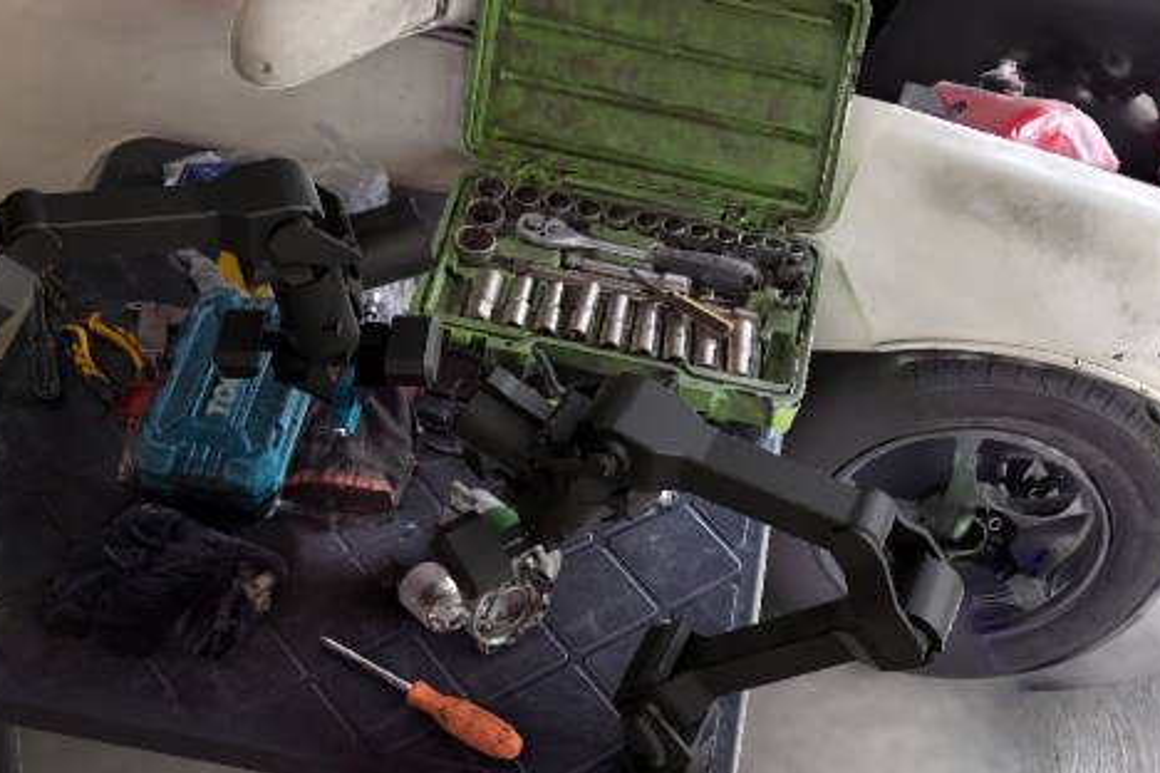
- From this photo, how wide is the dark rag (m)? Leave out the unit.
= 0.17
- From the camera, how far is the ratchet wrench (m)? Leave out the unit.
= 2.00
